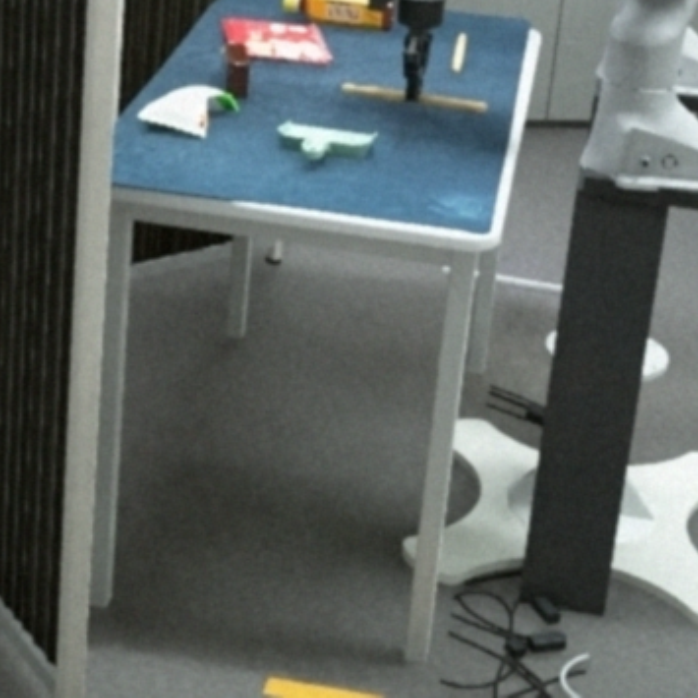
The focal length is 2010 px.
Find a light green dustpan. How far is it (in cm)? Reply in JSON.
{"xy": [297, 134], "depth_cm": 310.7}
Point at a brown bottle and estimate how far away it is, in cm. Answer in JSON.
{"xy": [231, 81], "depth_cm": 324.1}
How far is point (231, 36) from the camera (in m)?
3.551
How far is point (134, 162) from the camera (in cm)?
292.9
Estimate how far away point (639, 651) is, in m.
3.155
